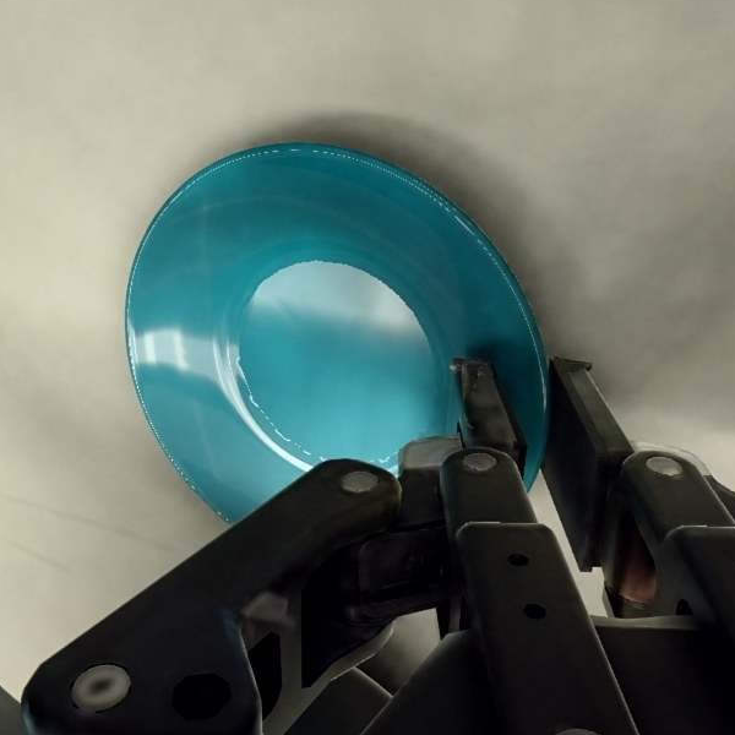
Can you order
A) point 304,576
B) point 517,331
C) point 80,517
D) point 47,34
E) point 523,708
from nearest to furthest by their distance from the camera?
point 523,708
point 304,576
point 517,331
point 47,34
point 80,517

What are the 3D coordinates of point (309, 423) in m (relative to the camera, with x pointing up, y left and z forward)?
(-0.013, 0.013, 0.199)

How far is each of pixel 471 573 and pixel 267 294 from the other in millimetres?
105

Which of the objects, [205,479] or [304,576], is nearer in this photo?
[304,576]

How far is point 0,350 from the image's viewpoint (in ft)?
0.762

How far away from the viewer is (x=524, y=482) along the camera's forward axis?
17.3cm

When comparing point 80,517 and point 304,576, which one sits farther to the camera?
point 80,517

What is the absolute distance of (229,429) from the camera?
0.206 metres

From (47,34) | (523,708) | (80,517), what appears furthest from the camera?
(80,517)

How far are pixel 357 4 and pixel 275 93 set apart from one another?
25mm

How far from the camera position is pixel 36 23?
0.191 metres

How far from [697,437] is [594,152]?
0.059 metres

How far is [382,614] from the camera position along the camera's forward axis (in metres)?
0.126

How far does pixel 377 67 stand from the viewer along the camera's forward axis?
0.544 ft

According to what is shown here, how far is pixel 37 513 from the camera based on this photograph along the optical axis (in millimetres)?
251

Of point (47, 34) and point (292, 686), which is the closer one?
point (292, 686)

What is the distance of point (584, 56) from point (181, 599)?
11.4 centimetres

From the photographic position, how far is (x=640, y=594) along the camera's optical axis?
132 mm

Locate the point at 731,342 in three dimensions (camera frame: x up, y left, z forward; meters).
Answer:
(0.005, -0.068, 0.160)

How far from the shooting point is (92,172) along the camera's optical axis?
0.200 m

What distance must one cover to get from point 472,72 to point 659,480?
83 mm

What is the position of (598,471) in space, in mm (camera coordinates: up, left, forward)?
(-16, -36, 136)

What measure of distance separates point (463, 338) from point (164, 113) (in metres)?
0.082
